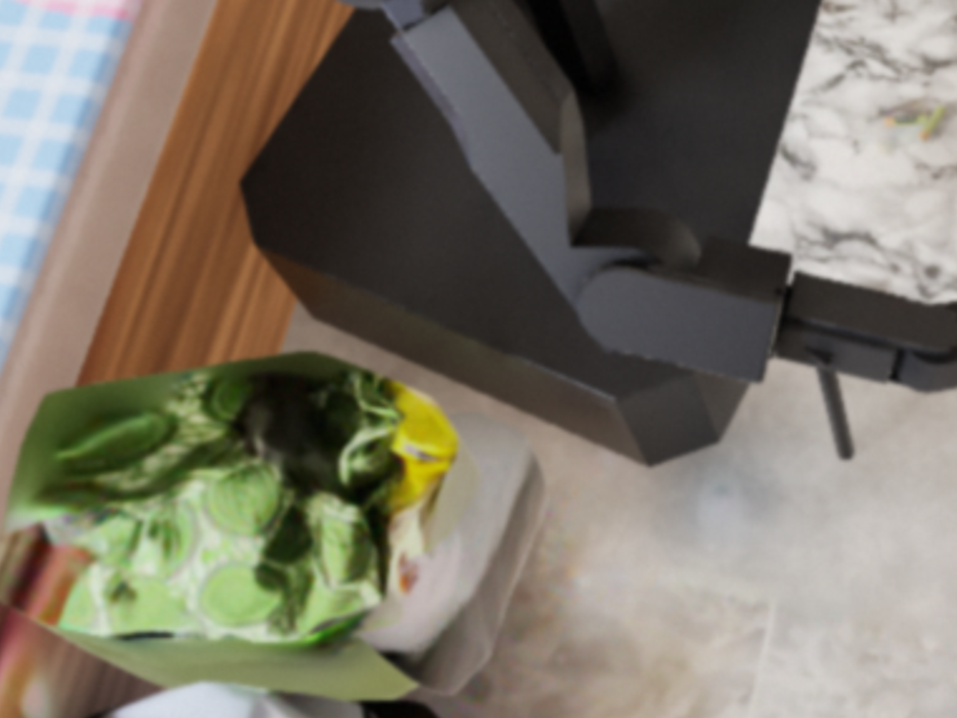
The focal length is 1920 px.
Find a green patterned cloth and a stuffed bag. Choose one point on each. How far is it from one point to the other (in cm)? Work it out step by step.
Green patterned cloth: at (287, 551), depth ≈ 188.3 cm
Stuffed bag: at (453, 621), depth ≈ 205.0 cm
Offset in the image plane ≈ 17.0 cm
Depth offset = 205.0 - 188.3 = 16.7 cm
Straight-line distance = sqrt(offset in the image plane^2 + depth offset^2) = sqrt(17.0^2 + 16.7^2) = 23.8 cm
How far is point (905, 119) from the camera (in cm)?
191.7
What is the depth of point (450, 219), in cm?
218.8
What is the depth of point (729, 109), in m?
2.21
